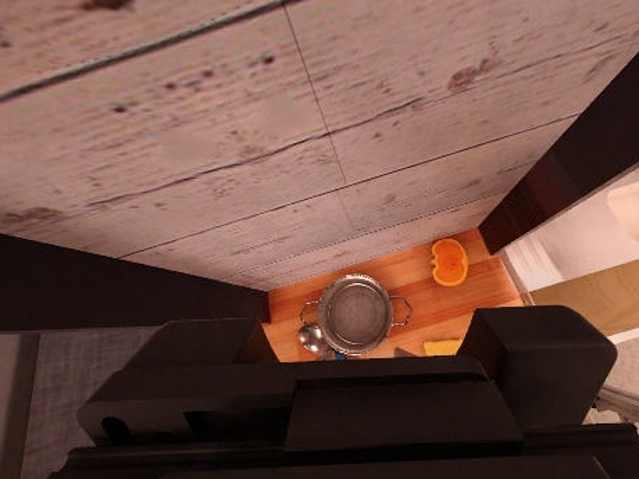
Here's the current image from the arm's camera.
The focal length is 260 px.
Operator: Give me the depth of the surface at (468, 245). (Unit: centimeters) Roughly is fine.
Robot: 34 centimeters.
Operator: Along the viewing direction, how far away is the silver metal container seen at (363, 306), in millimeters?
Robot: 362 millimeters.
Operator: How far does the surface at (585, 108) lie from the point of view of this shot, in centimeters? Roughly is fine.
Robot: 13 centimeters.
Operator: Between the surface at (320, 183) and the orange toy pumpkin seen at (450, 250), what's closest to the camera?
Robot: The surface at (320, 183).
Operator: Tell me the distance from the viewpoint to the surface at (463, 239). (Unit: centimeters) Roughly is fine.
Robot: 35 centimeters.
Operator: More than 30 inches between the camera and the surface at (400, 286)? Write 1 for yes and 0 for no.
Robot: 0
